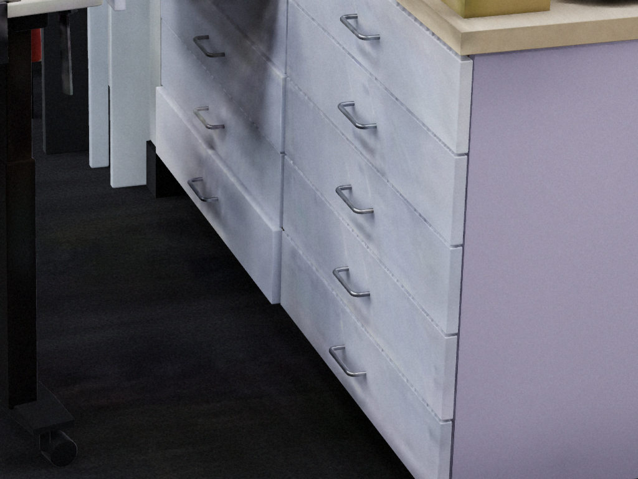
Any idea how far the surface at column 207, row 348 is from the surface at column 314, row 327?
Approx. 0.34 metres.
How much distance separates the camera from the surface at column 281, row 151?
Approx. 4.37 metres.
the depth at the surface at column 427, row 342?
Approx. 3.79 metres.
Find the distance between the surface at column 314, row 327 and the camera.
Approx. 4.31 metres.
